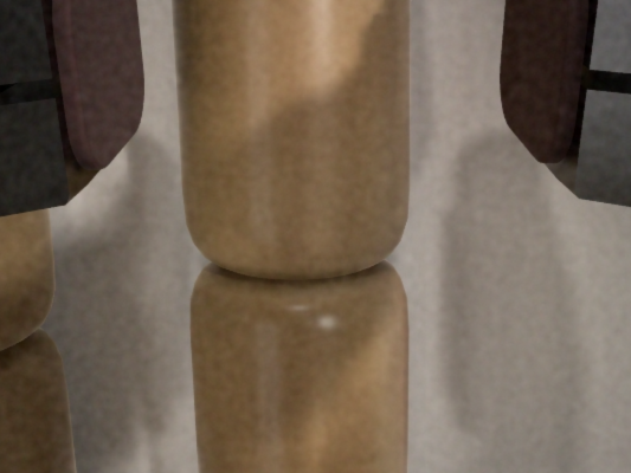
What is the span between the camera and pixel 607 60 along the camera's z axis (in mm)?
109

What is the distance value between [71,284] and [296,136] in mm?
86

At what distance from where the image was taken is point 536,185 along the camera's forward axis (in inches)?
8.11

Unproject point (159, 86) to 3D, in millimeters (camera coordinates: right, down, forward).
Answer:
(-37, -35, 200)

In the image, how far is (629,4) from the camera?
0.10m

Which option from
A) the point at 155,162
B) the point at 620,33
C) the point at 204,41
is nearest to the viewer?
the point at 620,33

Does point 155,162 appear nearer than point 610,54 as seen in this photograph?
No

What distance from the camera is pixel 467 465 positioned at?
0.732 ft

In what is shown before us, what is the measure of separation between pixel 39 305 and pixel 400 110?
0.282 feet

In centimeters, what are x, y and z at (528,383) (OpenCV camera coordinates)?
(5.4, 3.7, 21.8)

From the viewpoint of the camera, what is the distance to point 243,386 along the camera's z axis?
6.66 inches

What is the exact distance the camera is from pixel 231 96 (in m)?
0.16

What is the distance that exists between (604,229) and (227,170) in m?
0.10

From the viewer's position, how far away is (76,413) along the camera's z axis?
0.22 metres

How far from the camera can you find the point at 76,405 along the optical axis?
0.719 feet

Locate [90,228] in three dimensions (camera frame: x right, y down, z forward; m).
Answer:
(-0.055, -0.002, 0.208)

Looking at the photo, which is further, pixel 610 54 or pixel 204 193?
pixel 204 193

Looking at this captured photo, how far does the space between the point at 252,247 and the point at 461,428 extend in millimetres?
90

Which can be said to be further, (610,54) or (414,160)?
(414,160)

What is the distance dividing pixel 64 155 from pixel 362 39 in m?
0.06

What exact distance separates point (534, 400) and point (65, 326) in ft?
0.39

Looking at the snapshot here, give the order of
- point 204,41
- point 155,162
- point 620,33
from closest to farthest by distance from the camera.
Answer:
point 620,33 → point 204,41 → point 155,162

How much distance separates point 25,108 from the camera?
0.362ft
